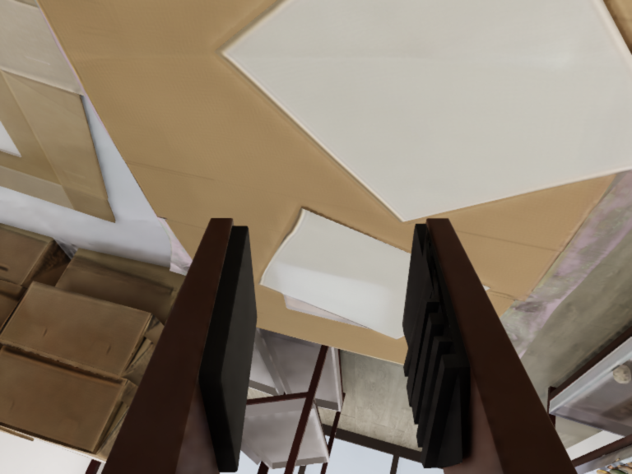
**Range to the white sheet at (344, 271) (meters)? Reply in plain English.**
The estimated depth of the white sheet at (344, 271) from the camera is 0.419 meters.

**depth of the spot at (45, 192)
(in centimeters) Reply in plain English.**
The spot at (45, 192) appears at a camera distance of 56.0 centimeters.

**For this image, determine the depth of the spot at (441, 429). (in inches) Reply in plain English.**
From where the picture was taken, the spot at (441, 429) is about 3.1 inches away.

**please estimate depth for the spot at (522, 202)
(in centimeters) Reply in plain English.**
The depth of the spot at (522, 202) is 28.8 centimeters.

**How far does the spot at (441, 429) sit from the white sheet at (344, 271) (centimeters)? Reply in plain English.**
Measured point to point, the white sheet at (344, 271) and the spot at (441, 429) are 34.1 centimeters apart.

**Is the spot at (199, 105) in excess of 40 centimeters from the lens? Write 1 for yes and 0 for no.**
0

